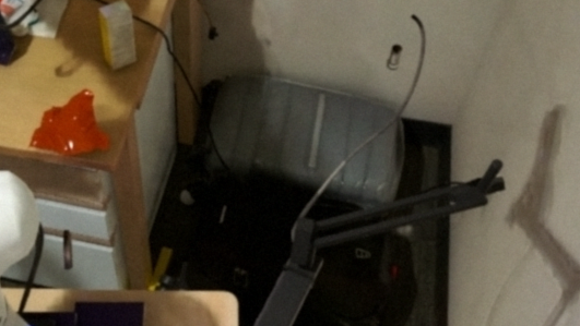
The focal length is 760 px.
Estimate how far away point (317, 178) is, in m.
2.02
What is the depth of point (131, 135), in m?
1.51
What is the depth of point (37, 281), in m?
1.98
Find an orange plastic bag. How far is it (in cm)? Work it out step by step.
Position in the image: (78, 119)
Opposite edges: (29, 143), (95, 119)
Span in pixels = √((95 - 29)² + (143 - 119)²) = 70 px
Actual span ≈ 12.6 cm
Distance from the camera = focal length × actual span / span in pixels = 760 × 12.6 / 70 = 136.8 cm
